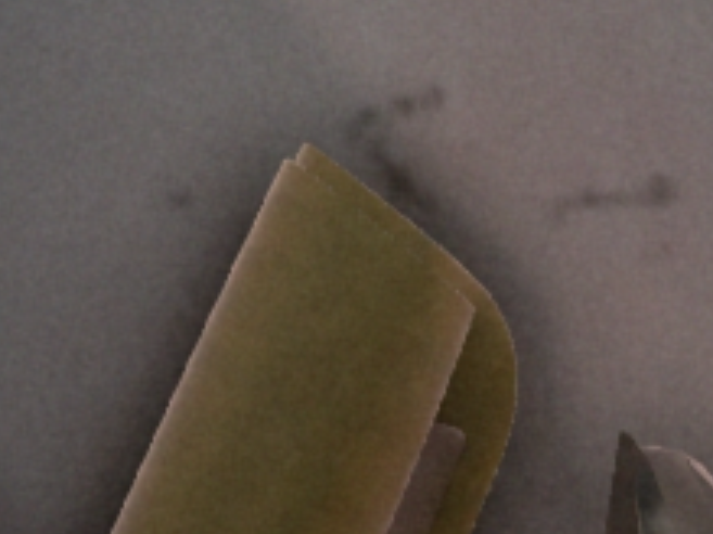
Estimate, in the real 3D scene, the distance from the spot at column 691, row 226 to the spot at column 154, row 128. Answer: 3.0cm
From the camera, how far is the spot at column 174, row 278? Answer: 11.0cm
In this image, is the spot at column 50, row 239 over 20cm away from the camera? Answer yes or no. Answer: No
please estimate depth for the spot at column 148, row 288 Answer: 11.0cm
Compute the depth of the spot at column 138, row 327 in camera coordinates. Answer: 11.0cm
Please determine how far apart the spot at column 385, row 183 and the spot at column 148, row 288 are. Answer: 1.4cm
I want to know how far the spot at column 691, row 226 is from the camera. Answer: 10.9cm
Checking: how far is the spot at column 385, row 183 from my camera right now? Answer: 10.9cm
